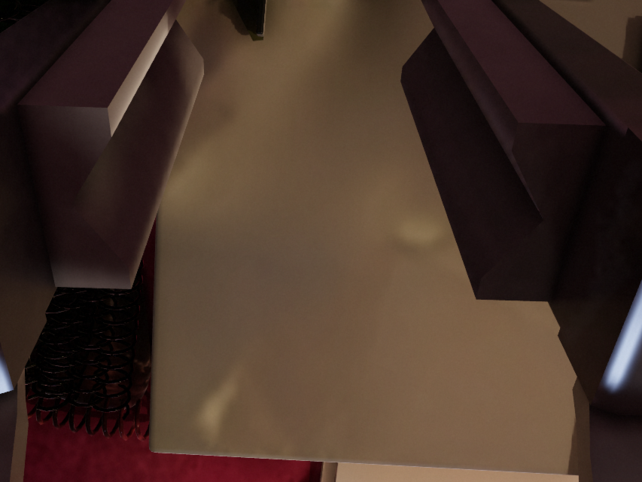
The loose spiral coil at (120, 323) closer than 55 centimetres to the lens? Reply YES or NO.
YES

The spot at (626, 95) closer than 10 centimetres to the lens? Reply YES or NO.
YES

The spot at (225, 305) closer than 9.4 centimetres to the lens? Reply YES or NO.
NO

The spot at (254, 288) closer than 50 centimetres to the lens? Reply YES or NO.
YES

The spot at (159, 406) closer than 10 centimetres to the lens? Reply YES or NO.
NO

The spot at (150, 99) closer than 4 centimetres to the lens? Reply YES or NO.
NO

